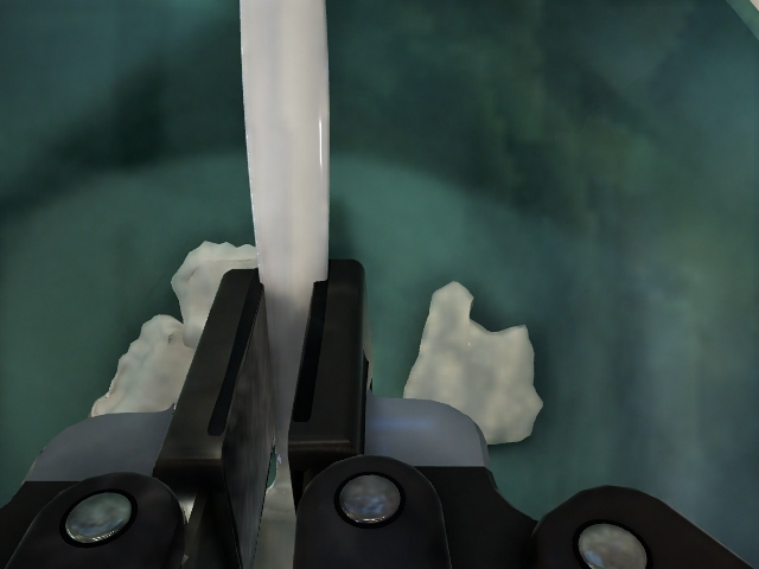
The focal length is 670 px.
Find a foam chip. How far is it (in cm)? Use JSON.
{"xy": [450, 353], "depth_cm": 13.5}
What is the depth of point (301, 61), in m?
0.077
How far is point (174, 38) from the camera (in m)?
0.122
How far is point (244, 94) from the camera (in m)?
0.079
